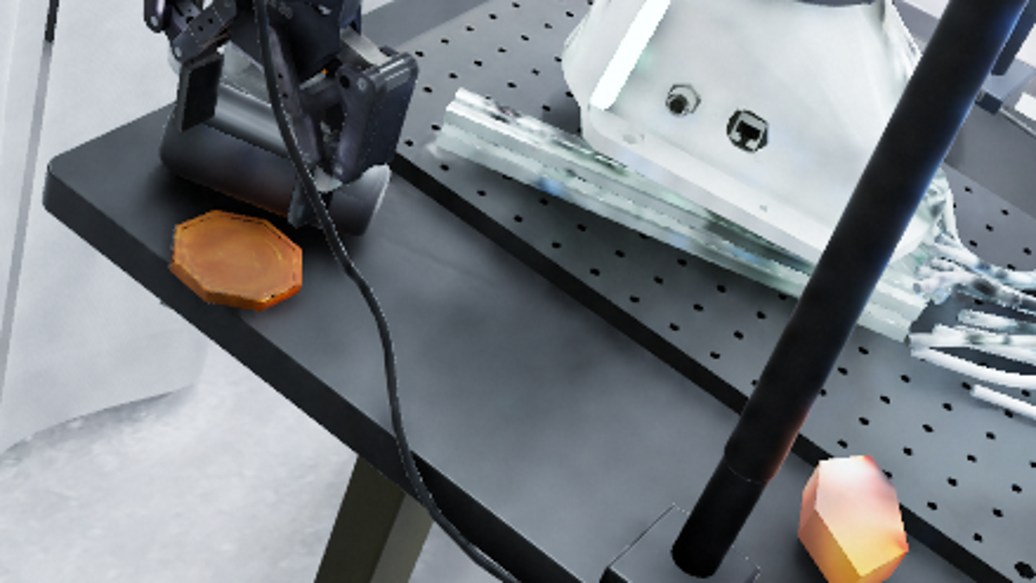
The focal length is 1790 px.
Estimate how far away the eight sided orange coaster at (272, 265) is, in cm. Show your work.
Real size ≈ 6.4 cm
Edges: (172, 248), (301, 273)
Size in pixels = sqrt((301 - 172)^2 + (273 - 248)^2) = 131 px
Distance from the camera = focal length * real size / size in pixels = 1790 * 6.4 / 131 = 87.5 cm
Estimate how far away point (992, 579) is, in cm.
84.1
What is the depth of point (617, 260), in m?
0.943
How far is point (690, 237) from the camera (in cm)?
95.9
